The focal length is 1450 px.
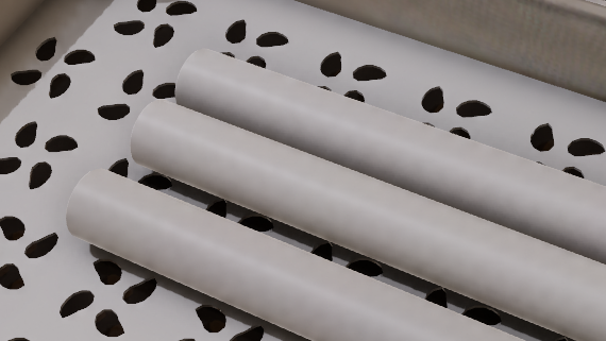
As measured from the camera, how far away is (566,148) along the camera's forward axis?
0.324m

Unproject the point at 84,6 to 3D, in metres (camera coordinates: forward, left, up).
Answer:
(0.380, 0.057, 0.043)

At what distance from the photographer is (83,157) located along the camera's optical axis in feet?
1.135

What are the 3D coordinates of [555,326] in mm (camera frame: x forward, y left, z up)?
(285, -50, -31)

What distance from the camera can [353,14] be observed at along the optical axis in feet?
1.178

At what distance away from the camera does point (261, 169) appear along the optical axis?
0.314m

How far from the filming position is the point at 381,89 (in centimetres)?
34.4

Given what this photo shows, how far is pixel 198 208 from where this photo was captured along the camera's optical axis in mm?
312

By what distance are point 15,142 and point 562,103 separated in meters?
0.131

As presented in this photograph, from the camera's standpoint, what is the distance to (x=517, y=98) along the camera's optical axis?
33.5 centimetres

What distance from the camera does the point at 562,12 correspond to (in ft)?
1.035

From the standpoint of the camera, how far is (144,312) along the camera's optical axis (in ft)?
1.030

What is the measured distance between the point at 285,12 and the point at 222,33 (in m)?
0.017

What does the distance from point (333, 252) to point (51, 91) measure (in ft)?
0.312

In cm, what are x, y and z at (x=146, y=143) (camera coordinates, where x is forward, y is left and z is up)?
(32.8, 3.5, 0.6)

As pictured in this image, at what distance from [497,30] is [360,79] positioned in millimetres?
38

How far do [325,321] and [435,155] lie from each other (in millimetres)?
45
